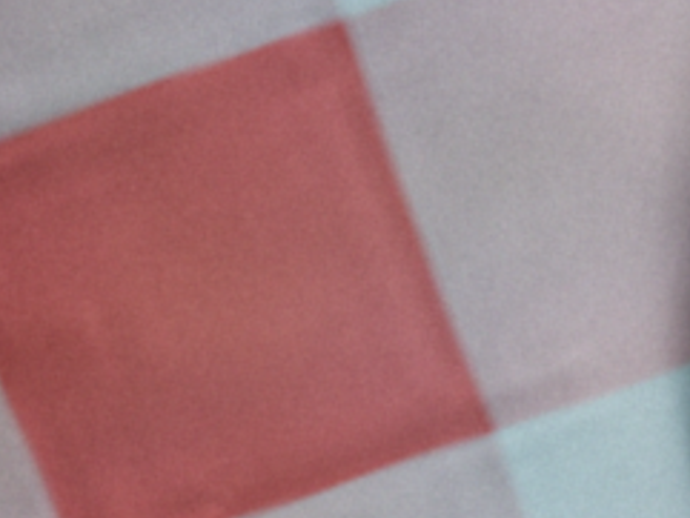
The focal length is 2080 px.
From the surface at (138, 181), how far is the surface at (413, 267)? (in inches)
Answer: 1 inch
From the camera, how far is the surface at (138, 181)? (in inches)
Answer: 7 inches
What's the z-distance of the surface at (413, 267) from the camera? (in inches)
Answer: 7 inches
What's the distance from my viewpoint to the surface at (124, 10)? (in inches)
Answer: 7 inches
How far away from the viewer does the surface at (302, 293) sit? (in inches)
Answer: 7 inches
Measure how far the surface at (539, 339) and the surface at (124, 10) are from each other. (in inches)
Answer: 2 inches
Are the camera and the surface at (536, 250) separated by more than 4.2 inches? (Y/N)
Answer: Y
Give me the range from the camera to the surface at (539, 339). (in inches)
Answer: 7 inches
